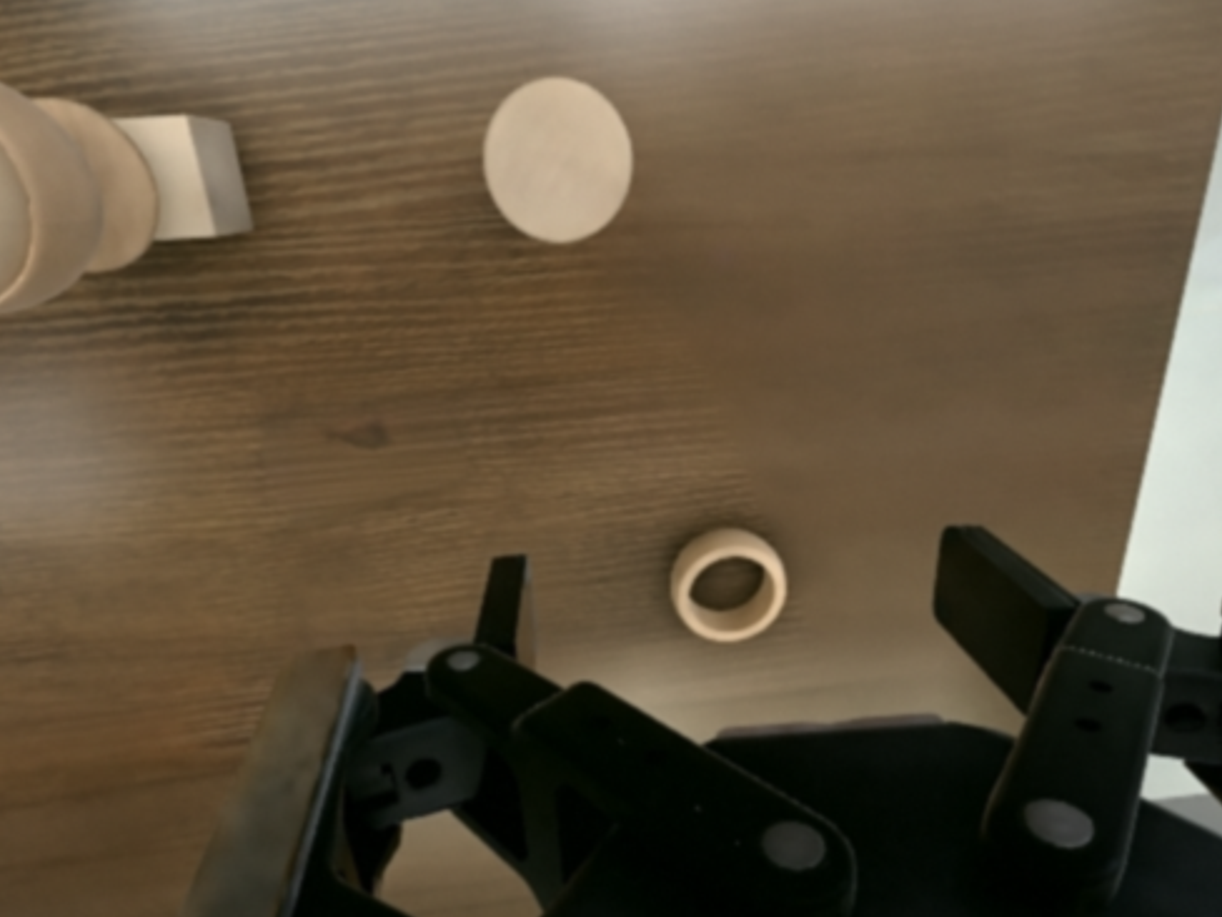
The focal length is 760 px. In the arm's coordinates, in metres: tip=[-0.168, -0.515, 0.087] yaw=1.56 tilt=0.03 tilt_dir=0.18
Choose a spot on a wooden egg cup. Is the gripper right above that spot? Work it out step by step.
Wooden egg cup: pixel (108, 186)
Going straight down, the gripper lands at: (664, 419)
Error right in the image ≈ -0.145 m
Error up in the image ≈ 0.081 m
Image right, in the arm's axes = (cos(yaw), sin(yaw)) = (cos(1.56), sin(1.56)) = (0.011, 1.000)
Image up, in the arm's axes = (-sin(yaw), cos(yaw)) = (-1.000, 0.011)
Move = error right × image right + error up × image up = -0.145 × (0.011, 1.000) + 0.081 × (-1.000, 0.011) = (-0.083, -0.144) m
Target = tip + move = (-0.168, -0.515) + (-0.083, -0.144) = (-0.251, -0.659) m
Length of the move = √((-0.083)² + (-0.144)²) = 0.166 m
Lined up (within 0.02 m)? 0.166 ≥ 0.02, so no
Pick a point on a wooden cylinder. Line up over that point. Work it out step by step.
Wooden cylinder: pixel (572, 146)
Going straight down, the gripper lands at: (664, 419)
Error right in the image ≈ -0.028 m
Error up in the image ≈ 0.084 m
Image right, in the arm's axes = (cos(yaw), sin(yaw)) = (cos(1.56), sin(1.56)) = (0.011, 1.000)
Image up, in the arm's axes = (-sin(yaw), cos(yaw)) = (-1.000, 0.011)
Move = error right × image right + error up × image up = -0.028 × (0.011, 1.000) + 0.084 × (-1.000, 0.011) = (-0.084, -0.027) m
Target = tip + move = (-0.168, -0.515) + (-0.084, -0.027) = (-0.252, -0.542) m
Length of the move = √((-0.084)² + (-0.027)²) = 0.088 m
Lined up before moving (within 0.02 m)? 0.088 ≥ 0.02, so no
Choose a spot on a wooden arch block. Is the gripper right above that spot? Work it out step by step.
Wooden arch block: pixel (214, 181)
Going straight down, the gripper lands at: (664, 419)
Error right in the image ≈ -0.125 m
Error up in the image ≈ 0.082 m
Image right, in the arm's axes = (cos(yaw), sin(yaw)) = (cos(1.56), sin(1.56)) = (0.011, 1.000)
Image up, in the arm's axes = (-sin(yaw), cos(yaw)) = (-1.000, 0.011)
Move = error right × image right + error up × image up = -0.125 × (0.011, 1.000) + 0.082 × (-1.000, 0.011) = (-0.083, -0.124) m
Target = tip + move = (-0.168, -0.515) + (-0.083, -0.124) = (-0.251, -0.639) m
Length of the move = √((-0.083)² + (-0.124)²) = 0.149 m
Lined up (within 0.02 m)? 0.149 ≥ 0.02, so no
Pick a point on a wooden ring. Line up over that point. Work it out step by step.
Wooden ring: pixel (770, 607)
Going straight down, the gripper lands at: (664, 419)
Error right in the image ≈ 0.037 m
Error up in the image ≈ -0.070 m
Image right, in the arm's axes = (cos(yaw), sin(yaw)) = (cos(1.56), sin(1.56)) = (0.011, 1.000)
Image up, in the arm's axes = (-sin(yaw), cos(yaw)) = (-1.000, 0.011)
Move = error right × image right + error up × image up = 0.037 × (0.011, 1.000) + (-0.070) × (-1.000, 0.011) = (0.070, 0.036) m
Target = tip + move = (-0.168, -0.515) + (0.070, 0.036) = (-0.098, -0.479) m
Length of the move = √(0.070² + 0.036²) = 0.079 m
Lined up before moving (within 0.02 m)? 0.079 ≥ 0.02, so no
